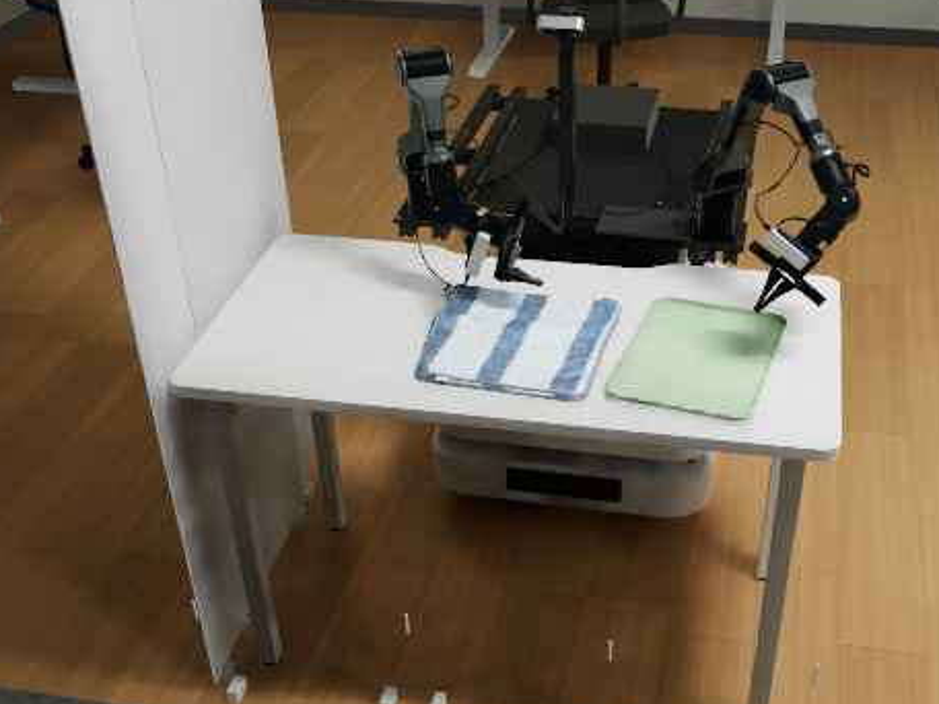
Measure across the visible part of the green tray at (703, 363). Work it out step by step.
True size ≈ 26.5 cm
Opposite edges: (628, 343), (769, 370)
Size in the image = sqrt((769 - 628)^2 + (370 - 343)^2) = 144 px
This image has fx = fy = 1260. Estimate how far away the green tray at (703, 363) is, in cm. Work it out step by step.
Distance from the camera = focal length * true size / size in the image = 1260 * 26.5 / 144 = 231.9 cm
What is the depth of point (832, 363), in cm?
228.8
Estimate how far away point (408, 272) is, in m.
2.57
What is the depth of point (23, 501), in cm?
320.2
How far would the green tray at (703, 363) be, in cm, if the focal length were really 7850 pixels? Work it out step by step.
Distance from the camera = focal length * true size / size in the image = 7850 * 26.5 / 144 = 1444.6 cm
